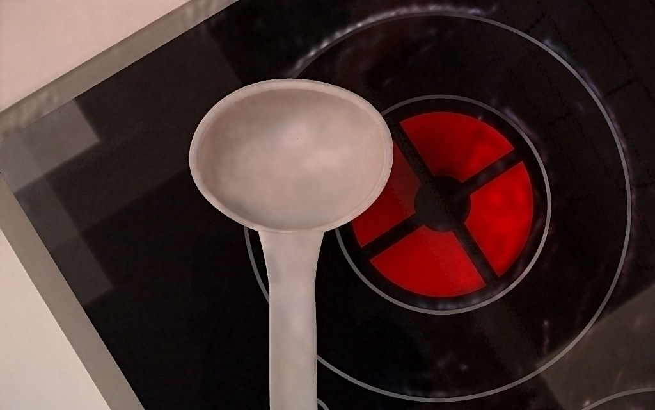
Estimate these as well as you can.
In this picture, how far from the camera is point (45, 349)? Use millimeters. 193 millimetres
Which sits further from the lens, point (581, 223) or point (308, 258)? point (581, 223)
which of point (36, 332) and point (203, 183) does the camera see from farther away point (36, 332)
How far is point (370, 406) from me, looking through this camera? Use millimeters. 193 millimetres
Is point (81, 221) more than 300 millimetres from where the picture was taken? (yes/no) no
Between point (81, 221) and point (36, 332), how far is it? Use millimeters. 32 millimetres
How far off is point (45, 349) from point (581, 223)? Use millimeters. 150 millimetres
